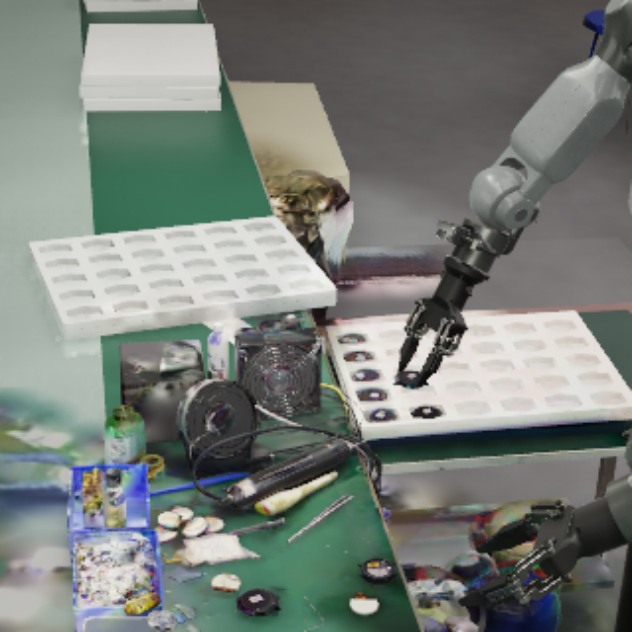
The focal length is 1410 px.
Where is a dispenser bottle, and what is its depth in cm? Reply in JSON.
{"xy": [131, 443], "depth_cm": 192.0}
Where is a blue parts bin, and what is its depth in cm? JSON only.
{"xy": [145, 603], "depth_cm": 161.1}
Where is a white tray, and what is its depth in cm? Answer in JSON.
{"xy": [536, 392], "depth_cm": 234.5}
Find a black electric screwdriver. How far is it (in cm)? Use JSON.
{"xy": [293, 473], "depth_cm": 191.0}
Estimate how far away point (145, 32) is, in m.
3.587
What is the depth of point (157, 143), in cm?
312.2
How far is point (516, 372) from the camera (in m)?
2.403
